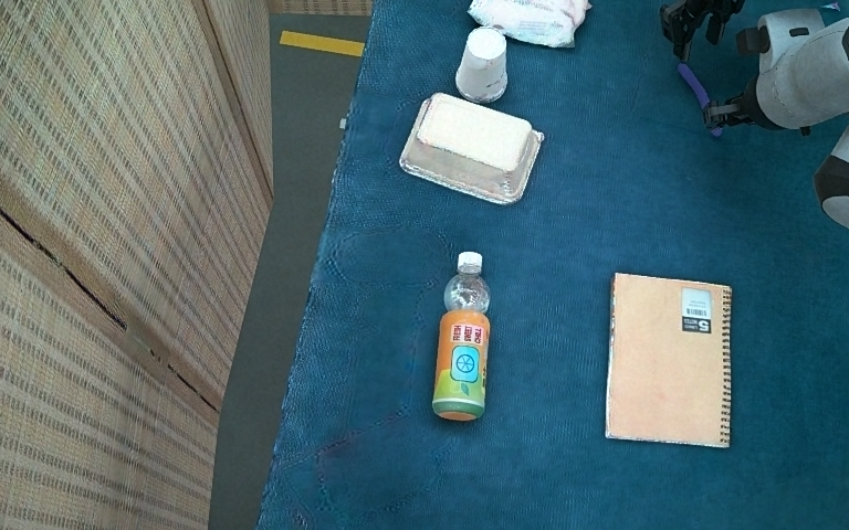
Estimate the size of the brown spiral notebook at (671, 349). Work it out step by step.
Actual size ≈ 20.8 cm
Endpoints: (668, 442), (675, 279)
Size in pixels = sqrt((675 - 668)^2 + (442 - 279)^2) = 163 px
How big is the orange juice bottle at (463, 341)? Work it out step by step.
Actual size ≈ 19.2 cm
Endpoints: (457, 419), (469, 265)
Size in pixels = sqrt((469 - 457)^2 + (419 - 265)^2) = 154 px
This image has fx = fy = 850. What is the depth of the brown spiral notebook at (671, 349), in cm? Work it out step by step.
Distance = focal length * actual size / size in pixels = 850 * 20.8 / 163 = 108.5 cm
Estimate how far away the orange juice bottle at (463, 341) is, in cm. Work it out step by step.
Distance = focal length * actual size / size in pixels = 850 * 19.2 / 154 = 106.0 cm
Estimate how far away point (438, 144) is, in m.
1.123
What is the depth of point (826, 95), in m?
0.843
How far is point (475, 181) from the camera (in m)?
1.145
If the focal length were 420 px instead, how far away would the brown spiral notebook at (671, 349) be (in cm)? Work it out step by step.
Distance = focal length * actual size / size in pixels = 420 * 20.8 / 163 = 53.6 cm
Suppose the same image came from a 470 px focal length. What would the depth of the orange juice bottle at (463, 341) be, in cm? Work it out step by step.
Distance = focal length * actual size / size in pixels = 470 * 19.2 / 154 = 58.6 cm
